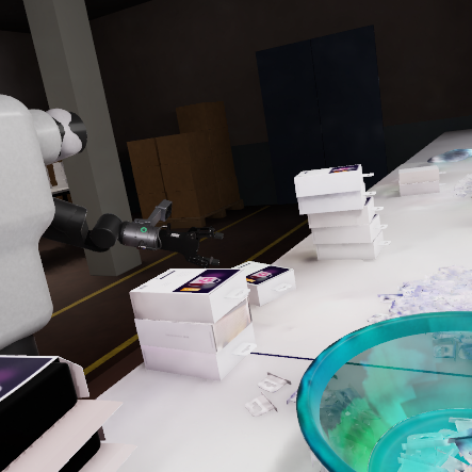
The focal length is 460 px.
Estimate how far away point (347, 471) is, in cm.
36.4
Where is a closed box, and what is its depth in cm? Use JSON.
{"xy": [209, 303], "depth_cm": 72.2}
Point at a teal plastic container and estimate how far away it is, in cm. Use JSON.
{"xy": [365, 385], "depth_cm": 57.5}
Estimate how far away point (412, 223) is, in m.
1.533
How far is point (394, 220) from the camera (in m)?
1.611
